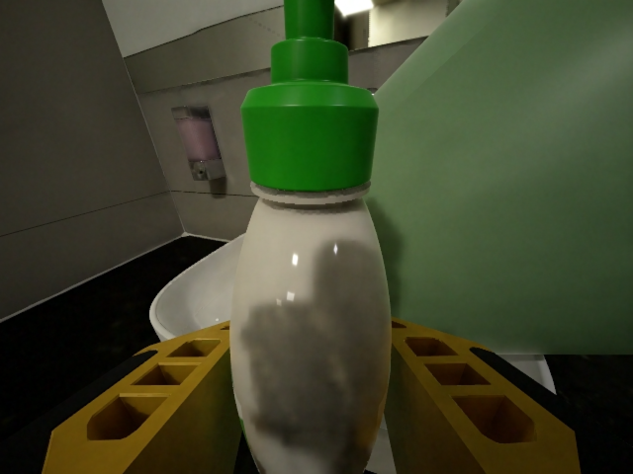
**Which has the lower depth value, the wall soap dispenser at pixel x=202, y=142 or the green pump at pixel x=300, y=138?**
The green pump.

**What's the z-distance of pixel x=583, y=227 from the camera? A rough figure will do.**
Approx. 9cm.

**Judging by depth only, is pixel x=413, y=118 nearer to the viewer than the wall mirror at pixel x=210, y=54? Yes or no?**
Yes.

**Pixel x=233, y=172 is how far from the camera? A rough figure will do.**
Approx. 59cm.

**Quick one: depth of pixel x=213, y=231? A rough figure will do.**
Approx. 73cm.

